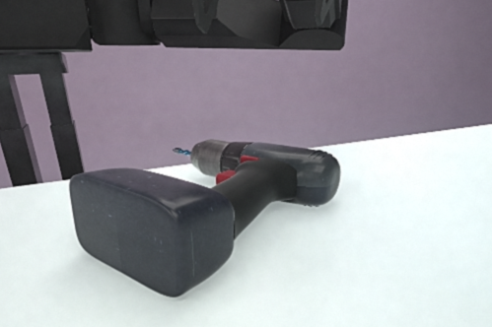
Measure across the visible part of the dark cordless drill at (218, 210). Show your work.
Physical span: about 21.1 cm
Opposite edges: (81, 247), (339, 178)
Span in pixels = sqrt((339 - 81)^2 + (247 - 178)^2) = 267 px
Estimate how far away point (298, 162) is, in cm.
30.2
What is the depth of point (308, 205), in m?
0.314
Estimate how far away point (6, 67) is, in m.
0.664
